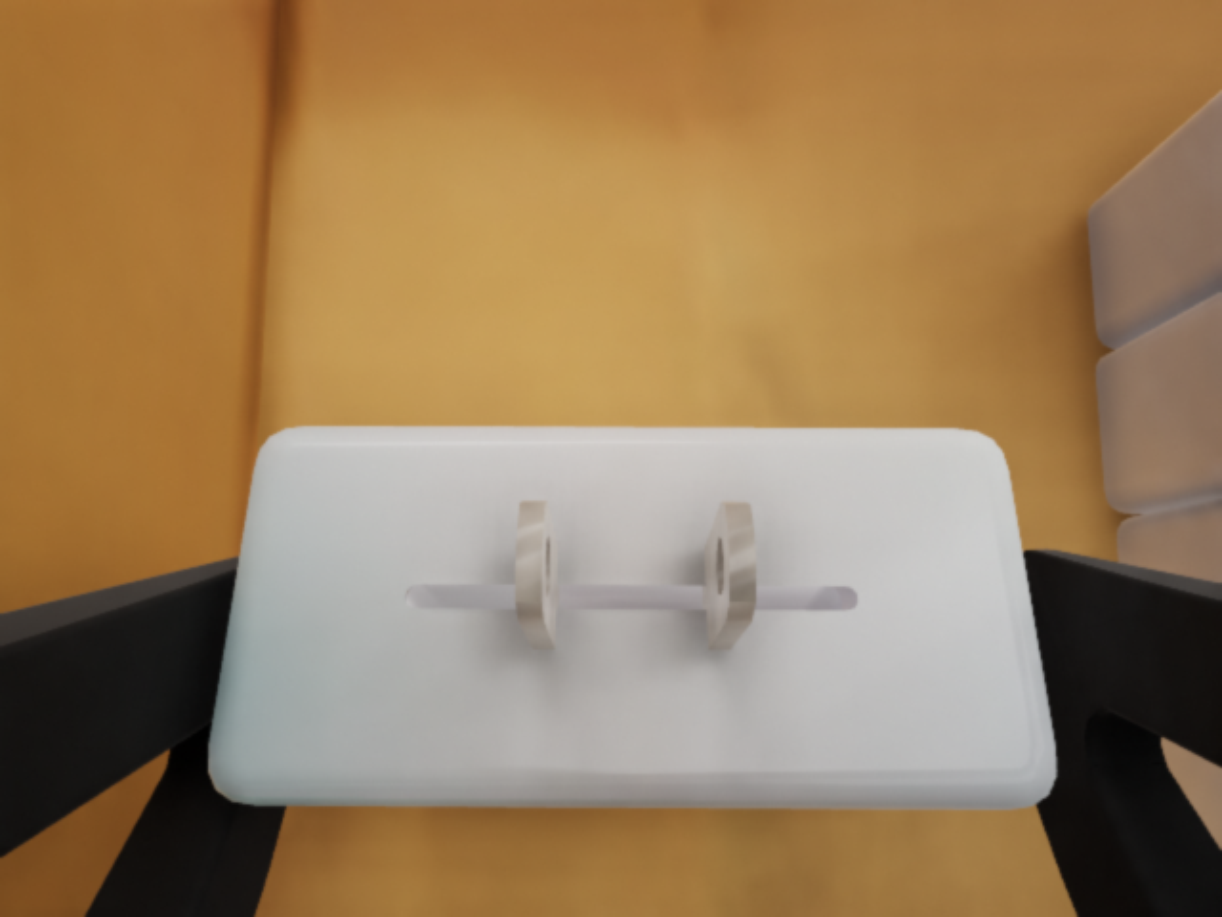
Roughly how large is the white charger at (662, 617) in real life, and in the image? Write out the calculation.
True size ≈ 5.2 cm
Edge pixels: (229, 615), (1034, 619)
Size in pixels = sqrt((1034 - 229)^2 + (619 - 615)^2) = 805 px
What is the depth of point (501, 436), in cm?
6.2
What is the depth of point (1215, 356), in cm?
9.9
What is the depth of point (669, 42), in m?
0.134
